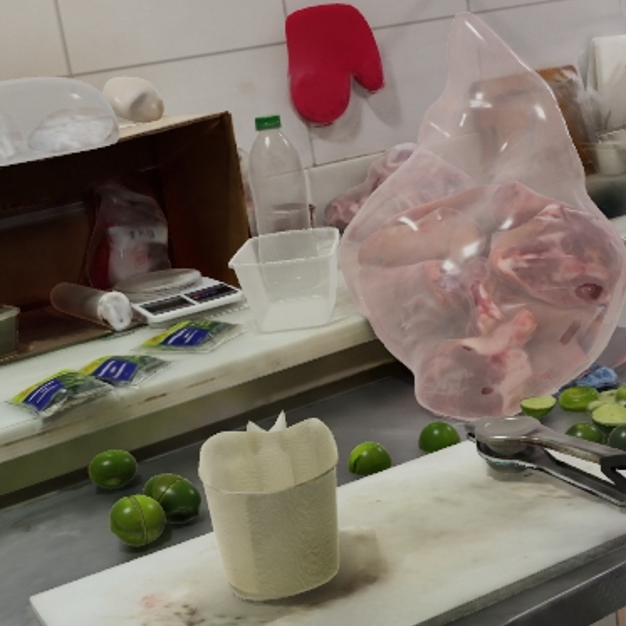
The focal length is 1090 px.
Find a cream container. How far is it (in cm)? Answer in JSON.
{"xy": [260, 472], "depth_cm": 102.1}
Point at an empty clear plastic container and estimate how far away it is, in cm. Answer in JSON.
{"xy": [301, 287], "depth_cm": 146.8}
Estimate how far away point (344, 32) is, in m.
2.079
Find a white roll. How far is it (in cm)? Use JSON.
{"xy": [99, 304], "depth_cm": 159.8}
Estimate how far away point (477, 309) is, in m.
1.315
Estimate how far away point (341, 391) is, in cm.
151.2
